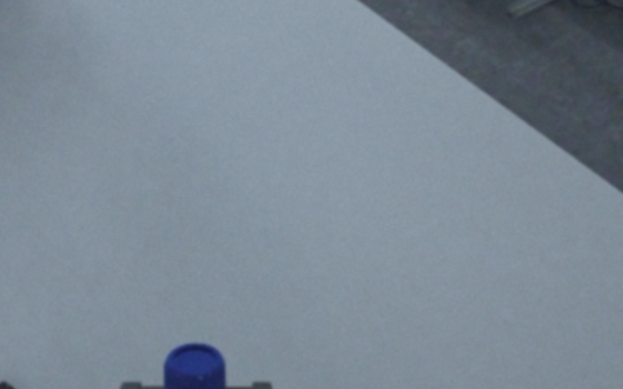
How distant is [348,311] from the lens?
35.4 centimetres

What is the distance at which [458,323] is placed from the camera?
0.358m

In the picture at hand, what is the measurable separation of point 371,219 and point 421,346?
0.090 m

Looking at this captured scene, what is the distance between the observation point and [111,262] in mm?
354

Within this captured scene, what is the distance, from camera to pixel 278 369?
32.5 cm

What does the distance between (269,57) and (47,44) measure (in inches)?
7.00

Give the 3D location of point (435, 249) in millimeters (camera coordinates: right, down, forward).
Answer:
(75, 35, 390)

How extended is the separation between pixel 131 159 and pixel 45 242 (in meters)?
0.084

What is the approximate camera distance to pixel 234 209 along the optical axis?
0.391 metres

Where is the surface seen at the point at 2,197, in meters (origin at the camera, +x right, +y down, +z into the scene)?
(-0.200, 0.002, 0.374)

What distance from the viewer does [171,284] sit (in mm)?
349

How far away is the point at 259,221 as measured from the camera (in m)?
0.387

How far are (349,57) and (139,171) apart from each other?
19.8 cm

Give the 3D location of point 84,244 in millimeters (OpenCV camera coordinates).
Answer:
(-139, 31, 359)

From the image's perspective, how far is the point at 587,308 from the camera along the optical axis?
376 mm

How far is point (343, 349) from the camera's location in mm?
338

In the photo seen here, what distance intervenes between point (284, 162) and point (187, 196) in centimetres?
7.2
